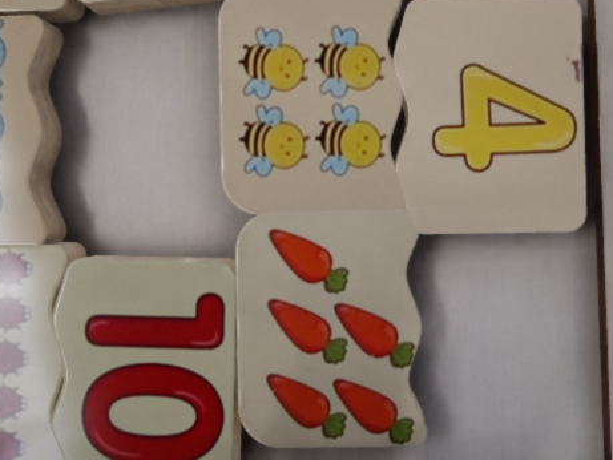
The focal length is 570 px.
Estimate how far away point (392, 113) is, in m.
0.09
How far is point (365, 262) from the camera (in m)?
0.08
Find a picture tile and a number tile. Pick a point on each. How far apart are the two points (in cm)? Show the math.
Picture tile: pixel (334, 115), depth ≈ 8.5 cm
Number tile: pixel (504, 170), depth ≈ 8.4 cm
Offset across the image ≈ 2.7 cm
Depth offset = 8.5 - 8.4 = 0.1 cm
Distance = √(offset across the image² + depth offset²) = √(2.7² + 0.1²) = 2.7 cm
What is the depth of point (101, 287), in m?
0.09
